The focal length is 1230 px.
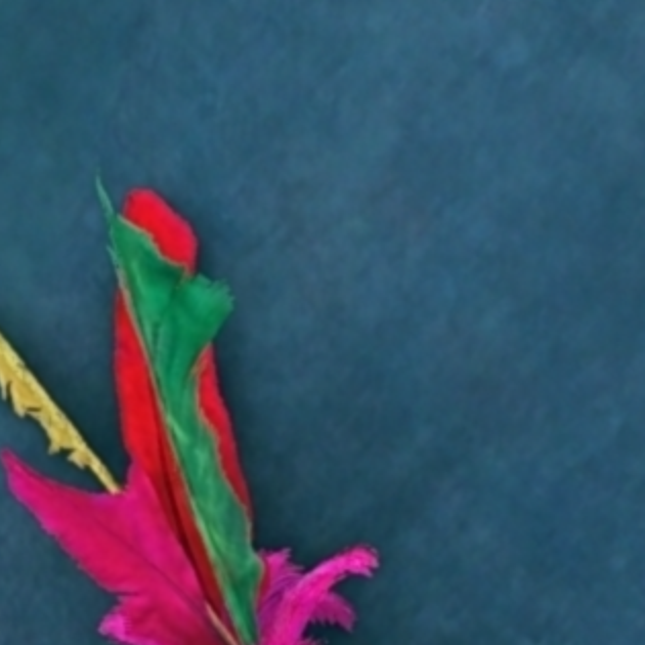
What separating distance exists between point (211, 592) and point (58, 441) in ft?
0.25

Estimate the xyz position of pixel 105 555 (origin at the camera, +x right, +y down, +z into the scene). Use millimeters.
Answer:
(-61, 66, 344)

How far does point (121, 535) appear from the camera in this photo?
34.7cm

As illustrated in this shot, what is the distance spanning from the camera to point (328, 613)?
37.4 centimetres

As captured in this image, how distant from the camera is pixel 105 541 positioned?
34.4 centimetres

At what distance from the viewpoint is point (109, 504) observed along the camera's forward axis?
0.35 m

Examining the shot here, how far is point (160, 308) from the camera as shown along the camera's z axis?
33.9 centimetres

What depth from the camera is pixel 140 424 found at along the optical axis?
37.0 cm

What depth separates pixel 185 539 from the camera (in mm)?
360

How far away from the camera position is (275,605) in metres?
0.36

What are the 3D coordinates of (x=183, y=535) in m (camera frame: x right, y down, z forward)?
(-0.041, 0.063, 0.361)
